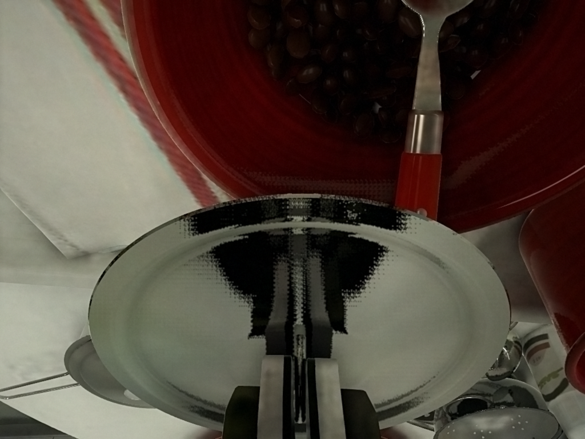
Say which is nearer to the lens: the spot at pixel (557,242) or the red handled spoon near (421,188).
The red handled spoon near (421,188)
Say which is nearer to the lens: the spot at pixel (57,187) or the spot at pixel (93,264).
The spot at pixel (57,187)
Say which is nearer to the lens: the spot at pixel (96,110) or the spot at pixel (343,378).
The spot at pixel (343,378)
